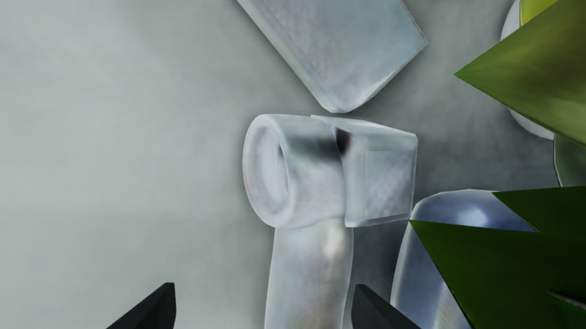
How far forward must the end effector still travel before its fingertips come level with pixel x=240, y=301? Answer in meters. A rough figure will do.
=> About 0.05 metres.
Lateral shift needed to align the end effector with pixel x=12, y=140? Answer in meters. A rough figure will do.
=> My estimate is 0.11 metres left.
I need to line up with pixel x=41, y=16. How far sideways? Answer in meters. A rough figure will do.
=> I'd say 0.09 metres left.
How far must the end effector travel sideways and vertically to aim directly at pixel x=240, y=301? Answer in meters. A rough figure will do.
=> I'd say 0.01 metres left and 0.05 metres down.
